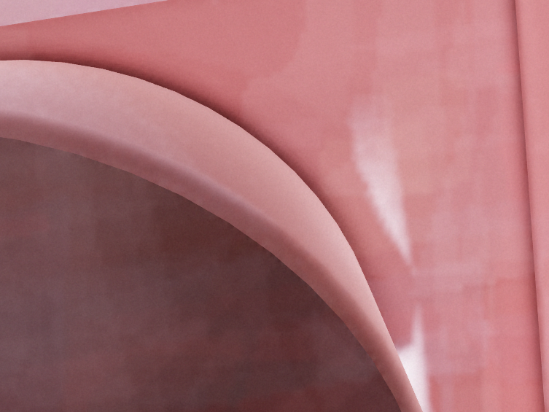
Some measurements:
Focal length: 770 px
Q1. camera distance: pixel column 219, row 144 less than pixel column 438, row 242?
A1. yes

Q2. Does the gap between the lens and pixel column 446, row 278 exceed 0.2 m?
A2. no

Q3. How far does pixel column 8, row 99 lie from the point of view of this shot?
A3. 0.077 m

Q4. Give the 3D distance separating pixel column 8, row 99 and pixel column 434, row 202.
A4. 0.069 m

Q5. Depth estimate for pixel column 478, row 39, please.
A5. 0.115 m

